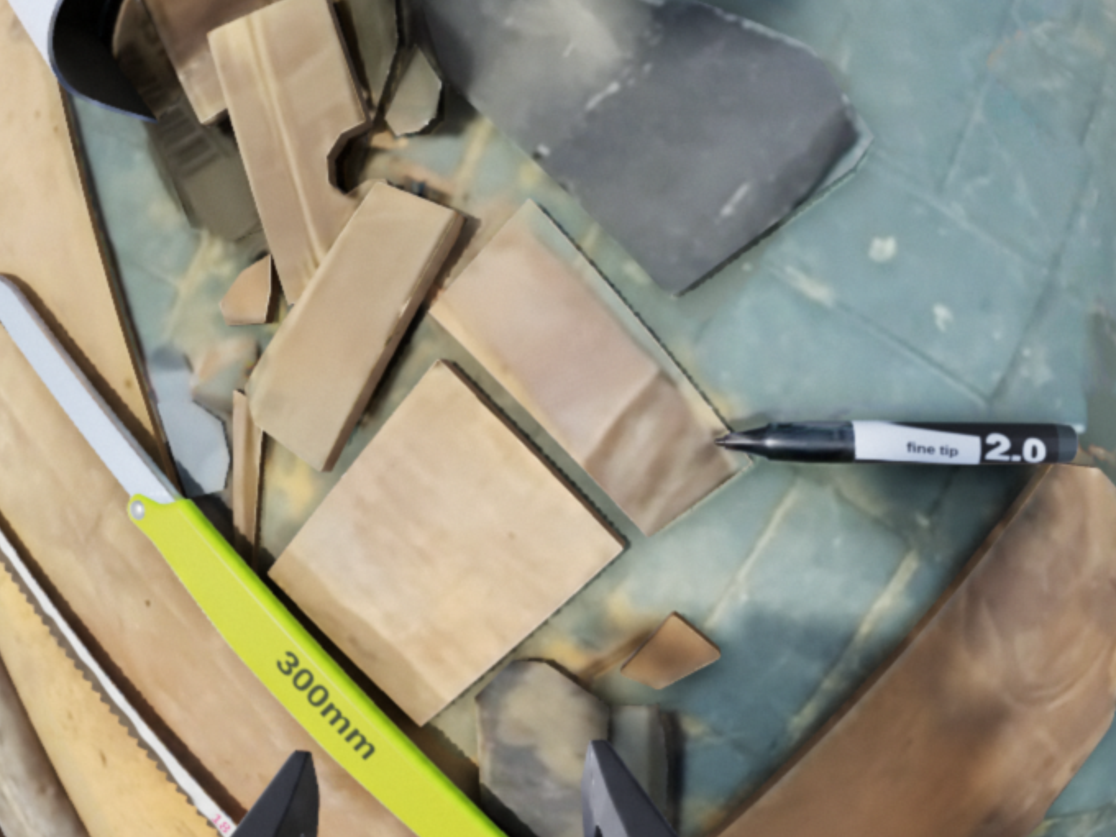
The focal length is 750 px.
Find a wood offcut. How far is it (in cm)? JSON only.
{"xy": [343, 304], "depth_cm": 22.9}
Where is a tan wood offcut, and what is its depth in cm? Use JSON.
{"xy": [429, 493], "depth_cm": 23.6}
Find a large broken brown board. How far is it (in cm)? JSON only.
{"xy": [939, 790], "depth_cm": 20.1}
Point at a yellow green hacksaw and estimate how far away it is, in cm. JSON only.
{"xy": [202, 552], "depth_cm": 25.3}
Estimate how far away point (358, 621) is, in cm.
25.3
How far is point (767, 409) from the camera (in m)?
0.207
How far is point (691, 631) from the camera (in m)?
0.220
